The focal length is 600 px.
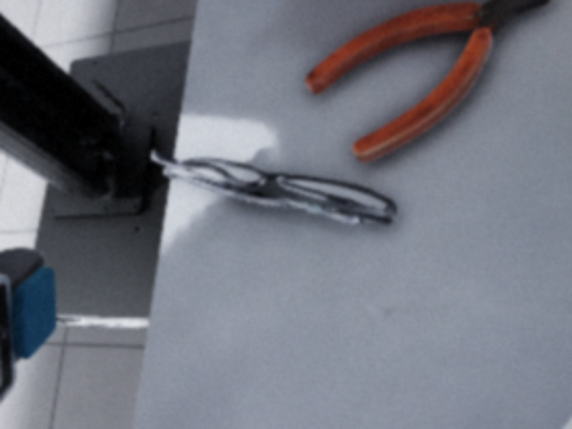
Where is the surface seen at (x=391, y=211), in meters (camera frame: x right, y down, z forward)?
(0.052, -0.001, 0.311)

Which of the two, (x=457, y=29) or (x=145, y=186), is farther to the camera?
(x=145, y=186)

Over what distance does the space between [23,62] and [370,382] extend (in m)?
0.73

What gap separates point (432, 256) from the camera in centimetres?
30.3

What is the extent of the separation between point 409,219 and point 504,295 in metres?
0.06

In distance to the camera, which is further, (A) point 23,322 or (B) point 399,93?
(B) point 399,93

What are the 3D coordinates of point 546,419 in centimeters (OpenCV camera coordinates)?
(10.8, 8.6, 26.7)

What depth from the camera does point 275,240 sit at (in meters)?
0.33

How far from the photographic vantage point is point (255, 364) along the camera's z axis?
0.31 m

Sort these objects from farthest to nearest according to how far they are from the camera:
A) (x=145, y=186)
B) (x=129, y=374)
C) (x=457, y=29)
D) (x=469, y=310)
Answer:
(x=129, y=374) → (x=145, y=186) → (x=457, y=29) → (x=469, y=310)

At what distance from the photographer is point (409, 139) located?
32.1cm

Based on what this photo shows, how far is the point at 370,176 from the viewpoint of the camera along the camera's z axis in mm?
326

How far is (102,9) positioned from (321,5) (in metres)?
1.54

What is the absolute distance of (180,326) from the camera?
1.071 feet

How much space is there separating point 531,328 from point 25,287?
0.22m

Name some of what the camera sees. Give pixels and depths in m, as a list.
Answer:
- black eyeglasses (211, 168): 0.317 m
- orange pliers (372, 147): 0.318 m

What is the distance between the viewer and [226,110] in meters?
0.37

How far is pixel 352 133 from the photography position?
1.107ft
